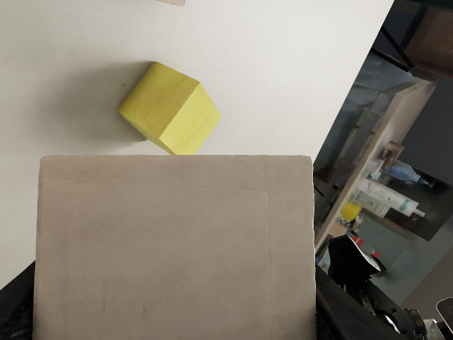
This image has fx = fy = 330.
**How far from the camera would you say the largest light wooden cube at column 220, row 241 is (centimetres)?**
9.2 cm

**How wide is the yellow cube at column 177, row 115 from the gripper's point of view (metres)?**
0.083 m

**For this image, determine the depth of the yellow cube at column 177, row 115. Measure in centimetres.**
27.5 cm

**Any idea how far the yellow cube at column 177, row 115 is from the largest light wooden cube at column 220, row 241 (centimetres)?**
19.7 cm

